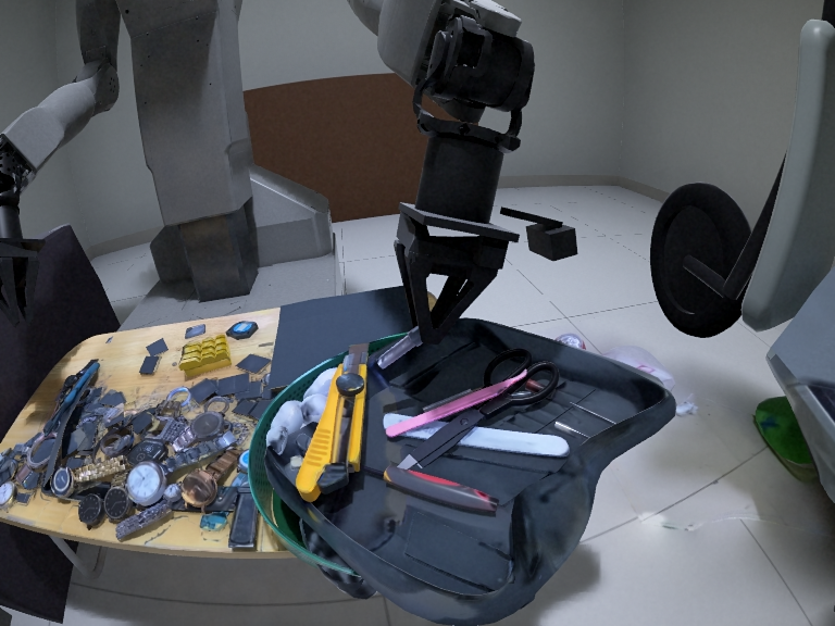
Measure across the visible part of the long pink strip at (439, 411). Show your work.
Physical span ≈ 12.5 cm
Edge pixels: (386, 434), (524, 377)
Span in pixels = √((524 − 386)² + (434 − 377)²) = 149 px
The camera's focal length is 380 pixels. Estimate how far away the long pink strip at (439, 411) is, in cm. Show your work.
Distance from the camera = focal length × physical span / span in pixels = 380 × 12.5 / 149 = 31.9 cm
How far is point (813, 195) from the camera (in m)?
0.348
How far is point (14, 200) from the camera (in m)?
0.273
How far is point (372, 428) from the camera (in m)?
0.315
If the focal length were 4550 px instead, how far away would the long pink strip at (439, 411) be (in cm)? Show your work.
Distance from the camera = focal length × physical span / span in pixels = 4550 × 12.5 / 149 = 381.7 cm
